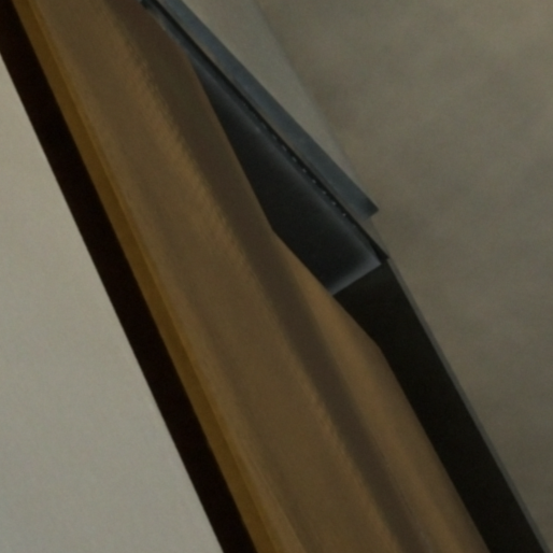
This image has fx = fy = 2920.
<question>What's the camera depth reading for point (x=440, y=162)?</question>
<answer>About 93.5 cm</answer>
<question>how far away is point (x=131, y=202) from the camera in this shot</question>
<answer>About 54.8 cm</answer>
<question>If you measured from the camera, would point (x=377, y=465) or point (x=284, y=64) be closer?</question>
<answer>Point (x=377, y=465)</answer>
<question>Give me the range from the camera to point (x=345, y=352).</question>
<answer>About 76.6 cm</answer>
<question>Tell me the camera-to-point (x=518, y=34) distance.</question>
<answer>About 94.4 cm</answer>
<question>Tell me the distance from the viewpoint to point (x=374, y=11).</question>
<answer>About 97.3 cm</answer>
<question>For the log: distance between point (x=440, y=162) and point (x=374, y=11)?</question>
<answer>About 6.8 cm</answer>
